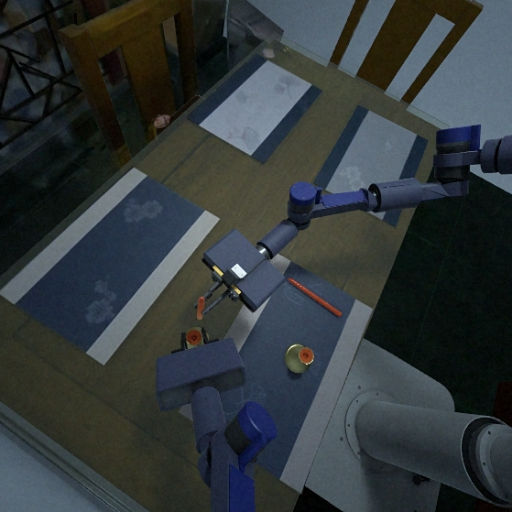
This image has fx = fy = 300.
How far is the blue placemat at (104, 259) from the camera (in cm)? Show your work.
Physical size ≈ 45.5 cm
Opposite edges: (50, 329), (164, 185)
Size in the image = sqrt((164 - 50)^2 + (329 - 185)^2) = 184 px
Distance from the camera = focal length * physical size / size in the image = 300 * 45.5 / 184 = 74.2 cm
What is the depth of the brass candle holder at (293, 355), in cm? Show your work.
Physical size ≈ 6.5 cm
Opposite edges: (285, 352), (310, 364)
Size in the image = sqrt((310 - 285)^2 + (364 - 352)^2) = 28 px
Distance from the camera = focal length * physical size / size in the image = 300 * 6.5 / 28 = 69.6 cm
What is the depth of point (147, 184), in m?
0.861
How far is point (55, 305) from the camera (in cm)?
69.1
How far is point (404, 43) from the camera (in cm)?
147.9
